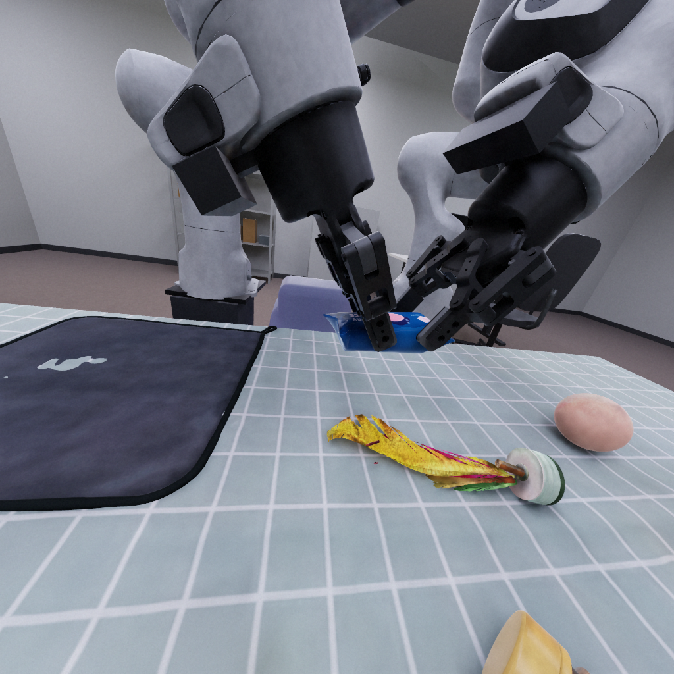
Does the spot at 60,436 appear deeper in the image than the spot at 314,581?
yes

Determine whether the pinkish ovoid at 605,427 is positioned at a distance of less than 0.1 m from the camera.
no

The black mat at 142,448: less than 0.4 m from camera?
yes

